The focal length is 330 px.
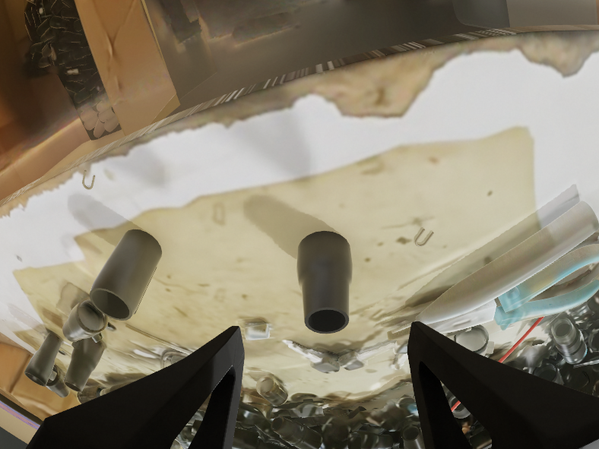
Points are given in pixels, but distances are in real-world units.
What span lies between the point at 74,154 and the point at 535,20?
0.852 meters

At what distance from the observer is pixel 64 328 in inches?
7.74

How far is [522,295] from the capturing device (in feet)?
0.542

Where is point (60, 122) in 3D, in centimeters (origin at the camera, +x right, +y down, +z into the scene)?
(-51.4, -21.1, 56.3)

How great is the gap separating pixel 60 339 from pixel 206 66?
0.712m

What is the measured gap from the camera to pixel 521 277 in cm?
14.7

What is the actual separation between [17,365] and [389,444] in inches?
15.67

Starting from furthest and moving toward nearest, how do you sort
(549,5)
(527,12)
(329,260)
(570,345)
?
1. (527,12)
2. (549,5)
3. (570,345)
4. (329,260)

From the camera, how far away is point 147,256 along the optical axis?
15.1 centimetres

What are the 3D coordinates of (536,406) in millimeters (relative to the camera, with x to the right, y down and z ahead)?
(42, 33, 43)

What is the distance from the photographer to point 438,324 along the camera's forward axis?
18.4 centimetres

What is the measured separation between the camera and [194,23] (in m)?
0.704

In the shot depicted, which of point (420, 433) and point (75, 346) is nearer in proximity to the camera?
point (75, 346)

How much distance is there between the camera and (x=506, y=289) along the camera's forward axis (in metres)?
0.152

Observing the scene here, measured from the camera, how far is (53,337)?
0.761 feet

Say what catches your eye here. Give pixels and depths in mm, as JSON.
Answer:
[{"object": "dark grey fitting", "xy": [328, 271], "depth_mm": 136}]

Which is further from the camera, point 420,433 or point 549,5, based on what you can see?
point 549,5

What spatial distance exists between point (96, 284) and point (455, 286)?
180 millimetres
